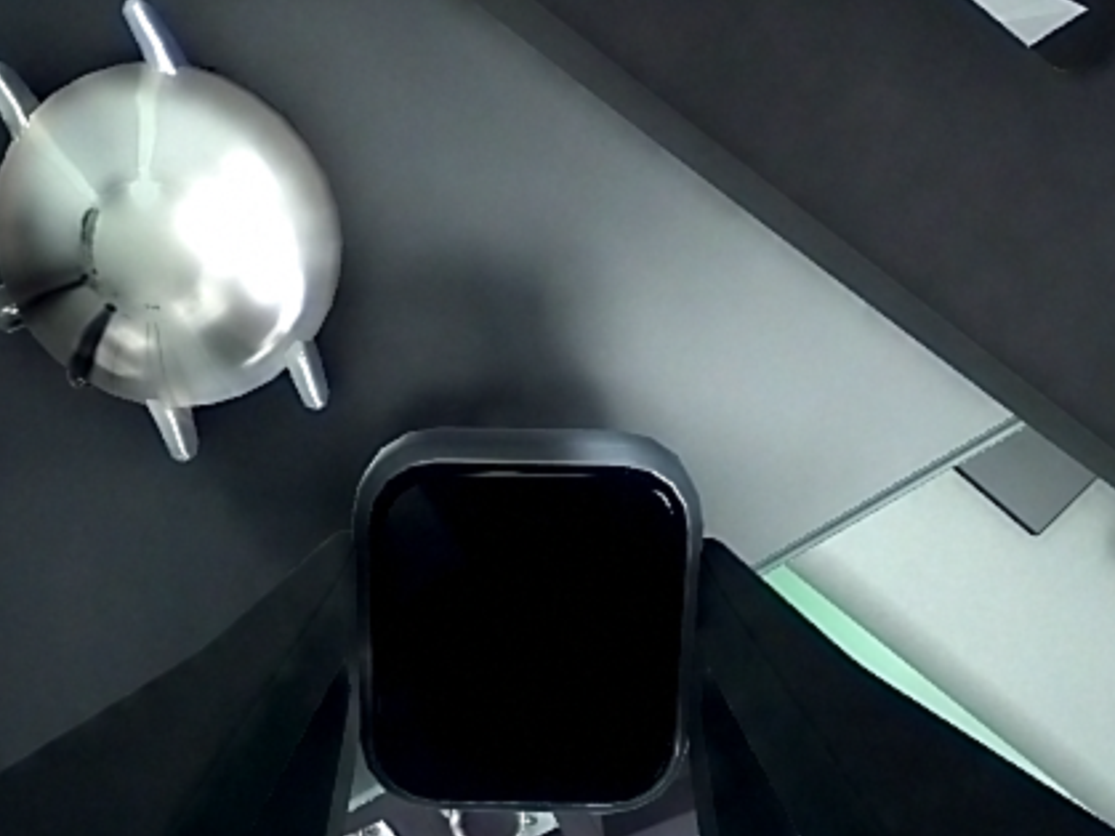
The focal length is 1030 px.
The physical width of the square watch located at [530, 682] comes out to 3.6 cm.
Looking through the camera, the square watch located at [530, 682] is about 11.0 cm away.
